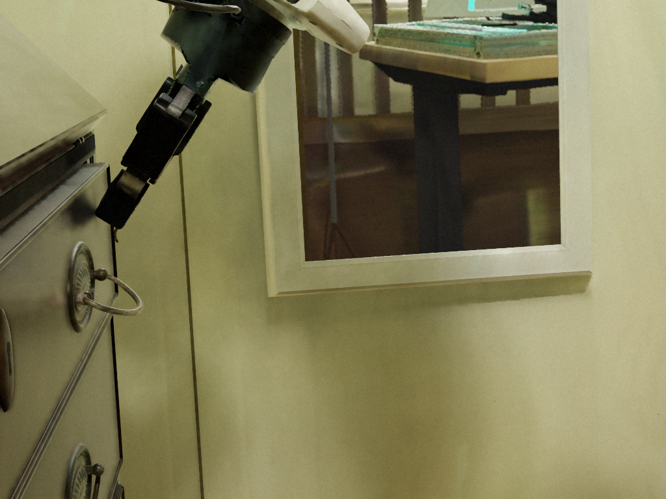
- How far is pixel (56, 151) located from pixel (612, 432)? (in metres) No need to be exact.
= 0.9
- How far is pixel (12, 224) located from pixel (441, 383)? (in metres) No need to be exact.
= 0.9
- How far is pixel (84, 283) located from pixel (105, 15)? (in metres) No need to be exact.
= 0.7
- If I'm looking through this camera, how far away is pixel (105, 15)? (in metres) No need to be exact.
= 1.4
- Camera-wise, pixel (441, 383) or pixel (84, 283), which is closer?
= pixel (84, 283)
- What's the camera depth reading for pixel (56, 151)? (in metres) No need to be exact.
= 0.8
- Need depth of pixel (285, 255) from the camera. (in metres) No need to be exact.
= 1.4
